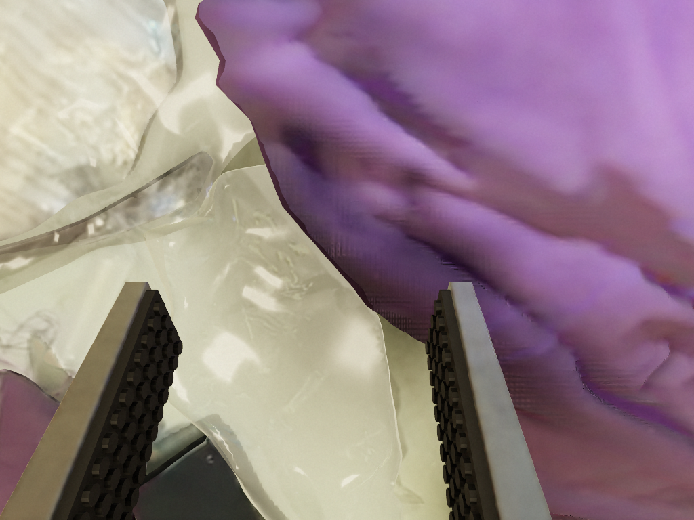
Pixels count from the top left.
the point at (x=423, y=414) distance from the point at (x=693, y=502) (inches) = 4
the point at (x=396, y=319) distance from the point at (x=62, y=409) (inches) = 5
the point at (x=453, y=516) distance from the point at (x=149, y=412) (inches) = 2
